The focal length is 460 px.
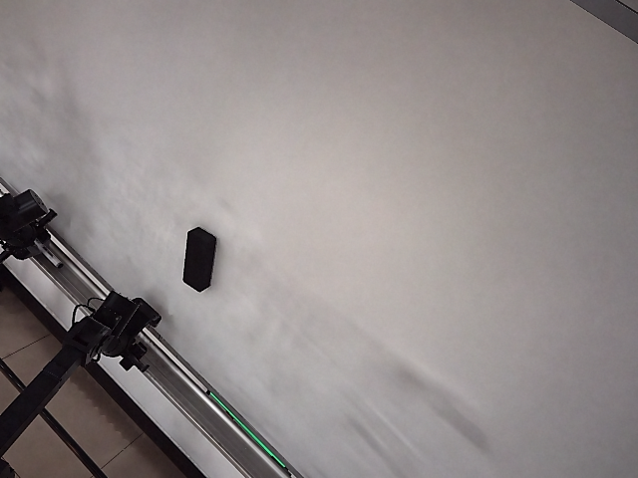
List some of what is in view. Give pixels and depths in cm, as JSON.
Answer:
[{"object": "eraser", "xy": [195, 276], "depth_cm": 89.2}]

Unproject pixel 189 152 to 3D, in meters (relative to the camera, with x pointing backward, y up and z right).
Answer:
(-0.821, 0.153, -0.230)

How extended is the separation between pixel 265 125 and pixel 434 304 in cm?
37.3

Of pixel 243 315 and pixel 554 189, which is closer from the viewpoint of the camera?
pixel 554 189

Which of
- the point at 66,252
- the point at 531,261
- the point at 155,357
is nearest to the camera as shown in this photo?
the point at 531,261

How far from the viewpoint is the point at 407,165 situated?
2.042 ft

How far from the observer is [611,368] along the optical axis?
0.583 meters

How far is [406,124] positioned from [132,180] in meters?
0.592

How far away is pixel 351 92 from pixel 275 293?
1.273 feet

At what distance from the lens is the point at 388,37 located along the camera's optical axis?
573mm

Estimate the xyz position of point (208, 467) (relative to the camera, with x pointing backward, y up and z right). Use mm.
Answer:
(-1773, -879, -423)

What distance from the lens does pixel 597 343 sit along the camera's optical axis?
1.903 ft

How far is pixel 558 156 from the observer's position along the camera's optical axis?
52.6 centimetres

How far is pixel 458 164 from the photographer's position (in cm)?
58.7

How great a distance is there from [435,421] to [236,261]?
1.455 feet

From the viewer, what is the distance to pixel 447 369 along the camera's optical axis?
0.711 m

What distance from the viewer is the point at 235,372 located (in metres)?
0.992

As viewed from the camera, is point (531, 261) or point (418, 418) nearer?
point (531, 261)
